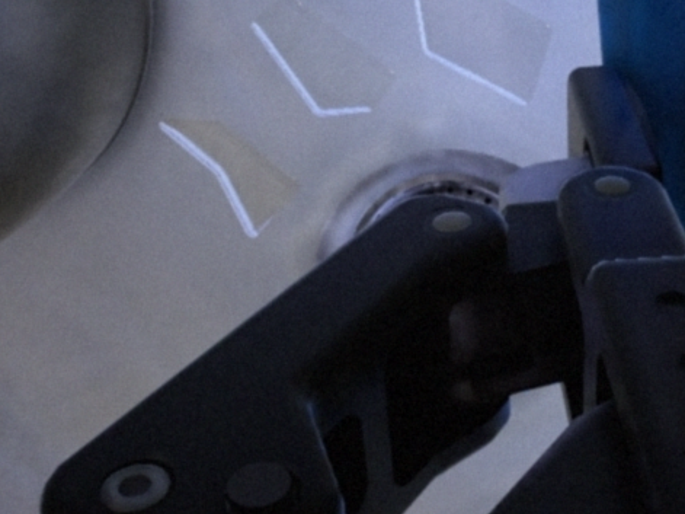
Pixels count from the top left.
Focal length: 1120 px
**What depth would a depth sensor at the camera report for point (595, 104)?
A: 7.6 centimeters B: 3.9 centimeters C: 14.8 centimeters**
C

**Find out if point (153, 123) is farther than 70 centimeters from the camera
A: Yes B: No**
B

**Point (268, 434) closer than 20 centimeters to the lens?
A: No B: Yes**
B

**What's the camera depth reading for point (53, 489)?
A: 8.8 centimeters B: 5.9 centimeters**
A

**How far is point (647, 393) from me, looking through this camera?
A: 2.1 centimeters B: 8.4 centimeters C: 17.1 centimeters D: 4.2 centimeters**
B

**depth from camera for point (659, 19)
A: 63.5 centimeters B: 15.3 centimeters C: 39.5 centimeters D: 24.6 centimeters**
B

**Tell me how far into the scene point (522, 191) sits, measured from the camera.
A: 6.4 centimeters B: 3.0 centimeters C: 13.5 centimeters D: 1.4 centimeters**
C

